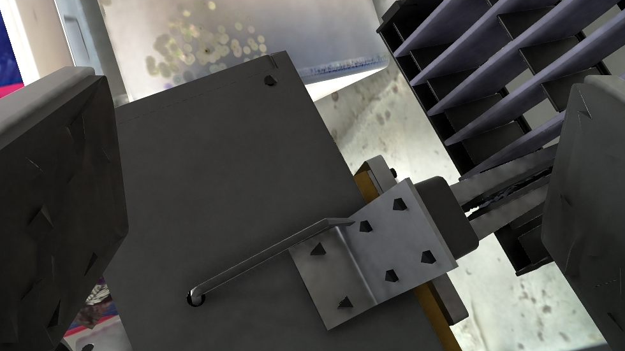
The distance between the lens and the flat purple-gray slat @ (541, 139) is 24 cm.
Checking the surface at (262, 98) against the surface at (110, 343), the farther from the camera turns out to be the surface at (262, 98).
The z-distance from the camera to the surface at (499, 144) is 26 cm.
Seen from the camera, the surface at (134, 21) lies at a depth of 25 cm.
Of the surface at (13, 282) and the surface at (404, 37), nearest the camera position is the surface at (13, 282).
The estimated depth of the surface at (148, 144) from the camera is 18 cm.
